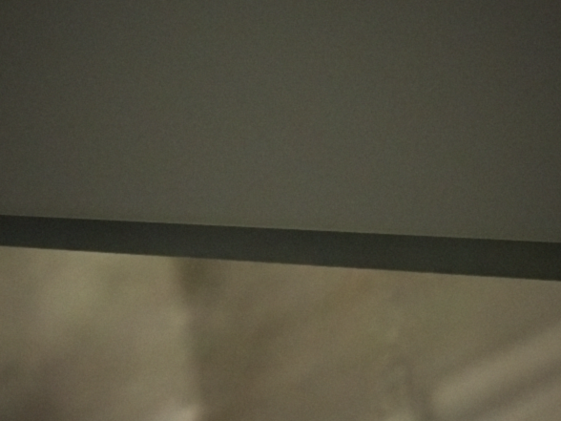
Measured from the camera, the surface at (143, 326) is 1.36 meters away.
The surface at (371, 243) has a depth from the camera of 0.58 meters.
Comparing how far the surface at (159, 303) and the surface at (385, 172) are from the camera, the farther is the surface at (159, 303).
The estimated depth of the surface at (13, 354) from the camera is 1.29 meters.
The surface at (345, 354) lies at roughly 1.49 meters from the camera.
Measured point to point, the surface at (143, 326) and the surface at (371, 243) are 0.79 meters apart.
